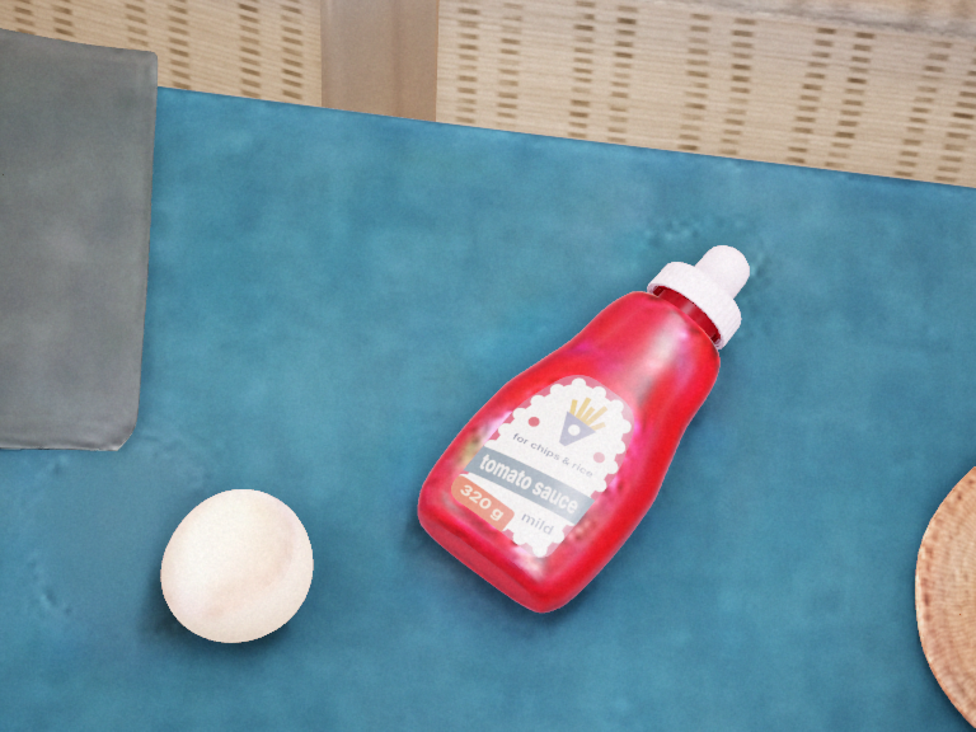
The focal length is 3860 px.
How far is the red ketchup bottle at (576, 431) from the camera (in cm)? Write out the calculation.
Physical span: about 7.6 cm
Edge pixels: (512, 380), (656, 495)
Span in the image = sqrt((656 - 512)^2 + (495 - 380)^2) = 184 px
Depth = focal length * physical span / span in the image = 3860 * 7.6 / 184 = 159.4 cm
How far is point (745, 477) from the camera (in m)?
1.599
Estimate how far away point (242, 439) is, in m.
1.603
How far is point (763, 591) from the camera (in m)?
1.579
